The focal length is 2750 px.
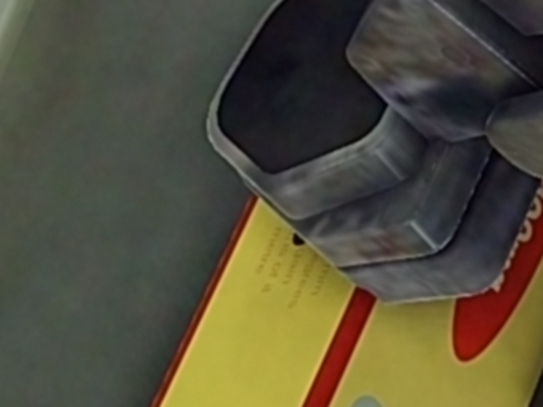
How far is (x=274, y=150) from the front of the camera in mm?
267

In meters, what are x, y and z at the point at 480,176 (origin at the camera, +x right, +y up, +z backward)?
(0.020, 0.003, -0.260)

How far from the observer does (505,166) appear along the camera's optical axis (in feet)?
0.857

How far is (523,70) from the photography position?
24.2 cm

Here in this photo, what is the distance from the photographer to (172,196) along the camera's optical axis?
0.310 metres

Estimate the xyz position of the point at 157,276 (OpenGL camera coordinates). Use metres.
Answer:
(-0.013, -0.008, -0.307)

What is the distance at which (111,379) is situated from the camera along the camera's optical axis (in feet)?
0.985

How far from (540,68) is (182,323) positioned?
7.7cm

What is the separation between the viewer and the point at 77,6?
30.9 centimetres

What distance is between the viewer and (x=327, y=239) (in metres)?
0.262

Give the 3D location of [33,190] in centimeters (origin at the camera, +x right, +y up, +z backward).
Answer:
(-2.6, 0.1, -30.1)

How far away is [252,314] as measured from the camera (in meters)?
0.280

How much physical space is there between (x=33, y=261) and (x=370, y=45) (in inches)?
2.55

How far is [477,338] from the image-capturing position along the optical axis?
10.92 inches
